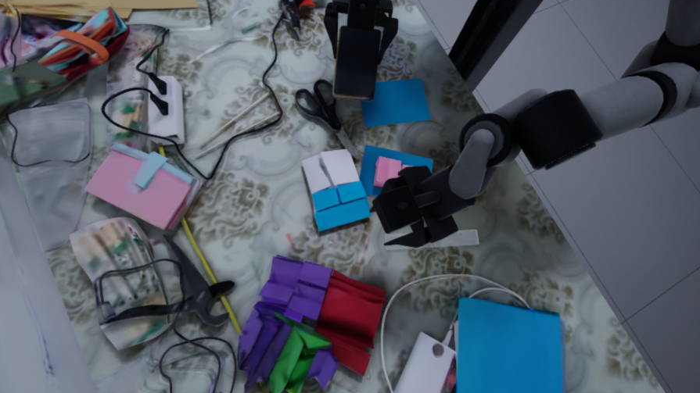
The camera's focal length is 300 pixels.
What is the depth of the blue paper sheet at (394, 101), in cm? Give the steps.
Real size: about 14.9 cm
Endpoints: (361, 105), (426, 98)
Size in the image = sqrt((426 - 361)^2 + (105 - 98)^2) = 65 px
Distance = focal length * real size / size in the image = 300 * 14.9 / 65 = 68.8 cm
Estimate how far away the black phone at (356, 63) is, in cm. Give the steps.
Real size: about 8.2 cm
Endpoints: (335, 61), (377, 66)
Size in the image = sqrt((377 - 335)^2 + (66 - 61)^2) = 42 px
Distance = focal length * real size / size in the image = 300 * 8.2 / 42 = 58.6 cm
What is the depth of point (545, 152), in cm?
28.4
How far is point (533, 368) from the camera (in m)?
0.55
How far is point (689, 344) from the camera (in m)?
1.39
